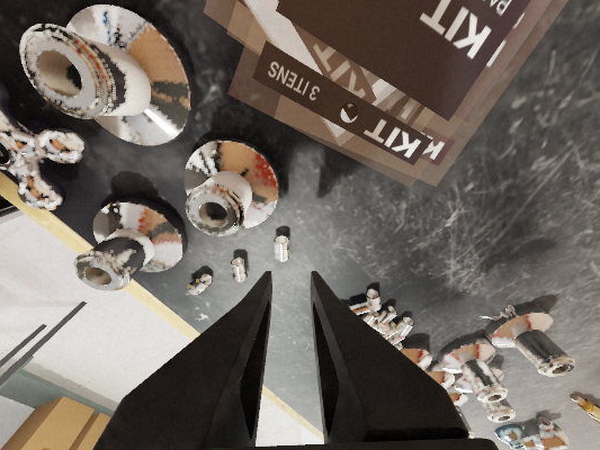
### please estimate depth for the round chrome fitting at pixel (123, 231)
A rough figure will do.
About 13 centimetres.

### Find the depth of the chrome cross handle at pixel (45, 146). A rough figure will do.
About 10 centimetres.

### Quick one: depth of the spot at (11, 199)? A rough figure will do.
About 14 centimetres.

### In three-dimensional space, how far apart are the chrome cross handle at pixel (45, 146) and the round chrome fitting at pixel (123, 231)? A rough figure will do.
About 5 centimetres.

### Work out whether the spot at (137, 89) or the spot at (464, 379) is the more distant one.
The spot at (464, 379).

### Please determine whether the spot at (364, 353) is closer to the camera than the spot at (524, 446).
Yes.

